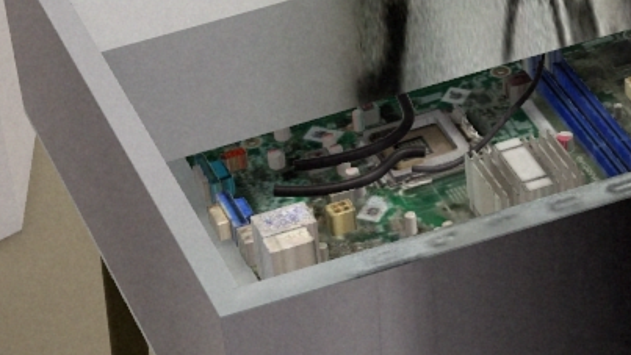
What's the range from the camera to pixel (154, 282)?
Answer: 1.30 meters
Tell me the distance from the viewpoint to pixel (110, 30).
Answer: 1.36 meters
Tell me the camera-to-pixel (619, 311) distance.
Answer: 1.25 meters
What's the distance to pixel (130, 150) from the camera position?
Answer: 1.28 meters
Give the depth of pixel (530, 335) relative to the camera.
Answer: 1.24 meters
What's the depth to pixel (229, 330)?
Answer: 1.18 meters
